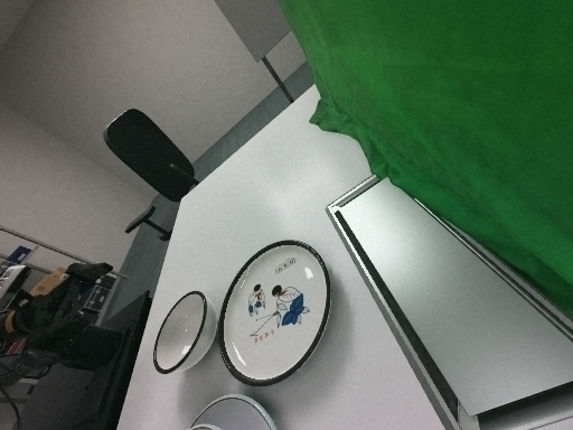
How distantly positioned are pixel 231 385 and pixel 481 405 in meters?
0.264

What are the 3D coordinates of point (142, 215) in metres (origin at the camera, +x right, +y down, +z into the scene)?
(-0.890, 0.003, 1.400)

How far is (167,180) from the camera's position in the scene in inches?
56.22

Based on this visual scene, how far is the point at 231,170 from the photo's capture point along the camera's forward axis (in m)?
0.754

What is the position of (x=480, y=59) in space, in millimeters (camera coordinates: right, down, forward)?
(111, -88, 129)

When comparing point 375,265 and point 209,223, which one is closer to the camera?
point 375,265

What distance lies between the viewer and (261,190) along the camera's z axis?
1.798 feet

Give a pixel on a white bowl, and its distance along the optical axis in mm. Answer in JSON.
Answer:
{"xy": [199, 316], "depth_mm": 389}

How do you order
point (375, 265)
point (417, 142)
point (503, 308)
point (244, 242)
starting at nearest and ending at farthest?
point (503, 308) < point (417, 142) < point (375, 265) < point (244, 242)

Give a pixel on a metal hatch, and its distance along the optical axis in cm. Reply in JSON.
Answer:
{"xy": [442, 279], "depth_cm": 21.9}

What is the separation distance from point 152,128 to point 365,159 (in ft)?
5.139

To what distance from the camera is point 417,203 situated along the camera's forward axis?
282 mm

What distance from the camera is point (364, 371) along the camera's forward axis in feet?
0.713

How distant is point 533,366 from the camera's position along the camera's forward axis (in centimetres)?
15.8

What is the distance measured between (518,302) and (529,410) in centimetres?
7.1

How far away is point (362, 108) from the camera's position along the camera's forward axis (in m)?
0.352

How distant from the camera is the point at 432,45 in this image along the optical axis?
155mm

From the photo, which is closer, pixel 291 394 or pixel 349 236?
pixel 291 394

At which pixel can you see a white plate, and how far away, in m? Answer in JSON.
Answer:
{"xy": [259, 338], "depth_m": 0.296}

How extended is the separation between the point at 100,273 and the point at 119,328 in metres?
0.247
